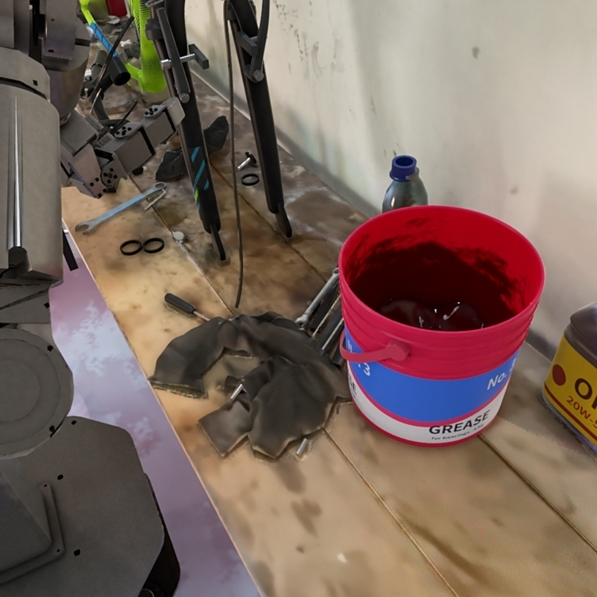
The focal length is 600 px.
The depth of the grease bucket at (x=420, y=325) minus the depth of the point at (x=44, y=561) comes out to -0.416 m.
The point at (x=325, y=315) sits 0.818 m from the camera.
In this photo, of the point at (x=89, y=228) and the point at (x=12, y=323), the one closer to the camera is the point at (x=12, y=323).
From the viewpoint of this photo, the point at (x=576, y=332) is 0.614 m away.
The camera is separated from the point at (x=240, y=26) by 0.814 m.
